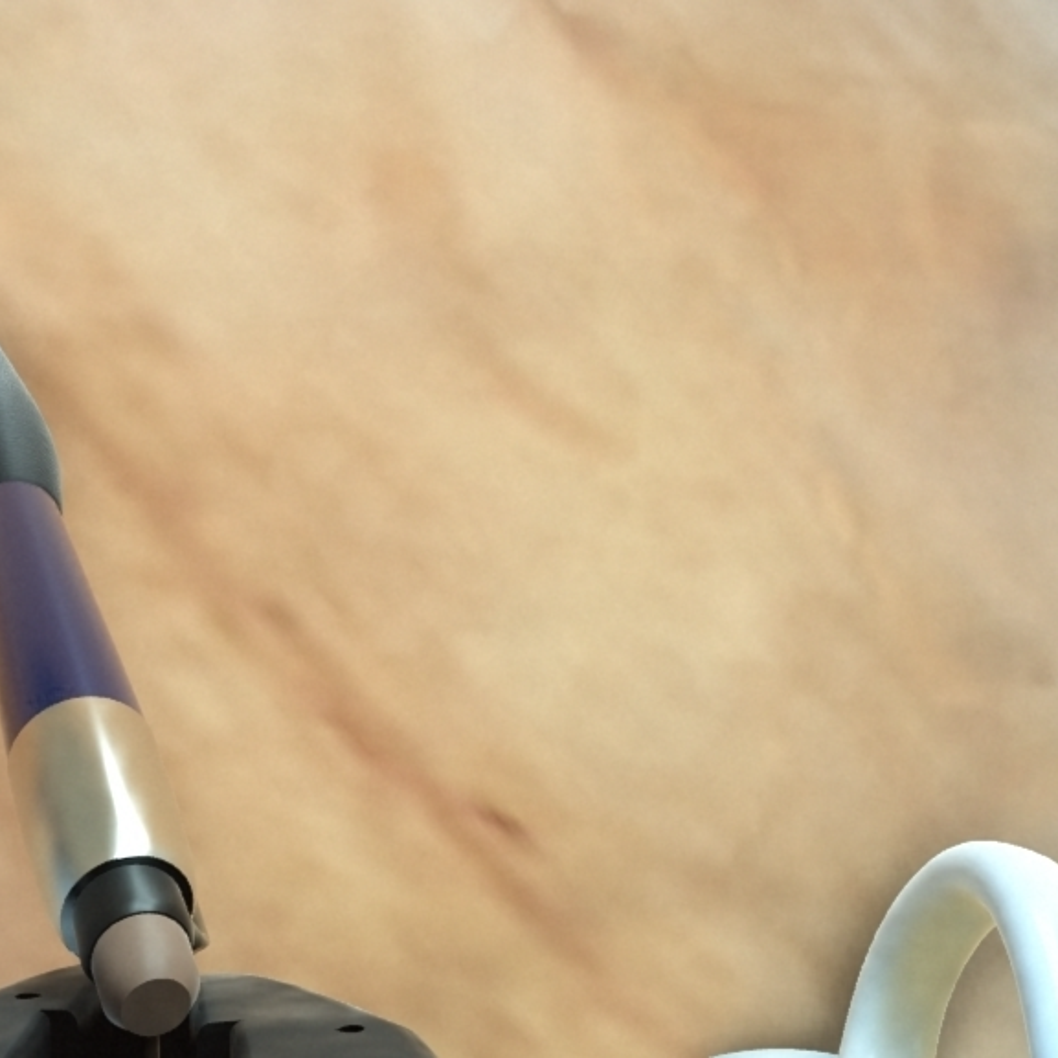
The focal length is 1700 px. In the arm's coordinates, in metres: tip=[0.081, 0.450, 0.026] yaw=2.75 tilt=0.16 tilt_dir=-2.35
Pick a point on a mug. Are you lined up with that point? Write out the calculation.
Mug: pixel (1016, 897)
Going straight down, the gripper lands at: (367, 824)
Error right in the picture ~ 0.068 m
Error up in the picture ~ -0.002 m
Picture right, in the arm's axes = (cos(yaw), sin(yaw)) = (cos(2.75), sin(2.75)) = (-0.924, 0.382)
Picture up, in the arm's axes = (-sin(yaw), cos(yaw)) = (-0.382, -0.924)
Move = error right * picture right + error up * picture up = 0.068 * (-0.924, 0.382) + (-0.002) * (-0.382, -0.924) = (-0.062, 0.028) m
Target = tip + move = (0.081, 0.450) + (-0.062, 0.028) = (0.019, 0.478) m
Length of the move = sqrt((-0.062)**2 + 0.028**2) = 0.068 m
Lined up (within 0.02 m)? 0.068 >= 0.02, so no
